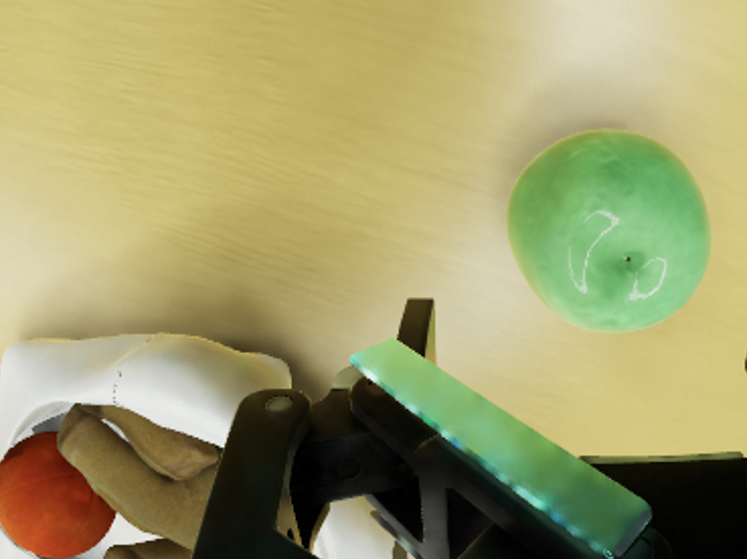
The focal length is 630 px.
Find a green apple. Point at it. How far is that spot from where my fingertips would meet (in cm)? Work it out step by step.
Where the fingertips would meet: pixel (593, 310), depth ≈ 17.0 cm
Green apple: pixel (634, 225), depth ≈ 20.5 cm
Ahead = object depth - fingertip depth = 20.5 - 17.0 = 3.5 cm
Right of the fingertips ≈ 2.2 cm
Down from the fingertips ≈ -3.0 cm
Distance = sqrt(ahead^2 + right^2 + down^2) = sqrt(3.5^2 + 2.2^2 + (-3.0)^2) = 5.1 cm
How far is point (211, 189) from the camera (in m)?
0.276
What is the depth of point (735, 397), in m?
0.332
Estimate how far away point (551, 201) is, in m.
0.216
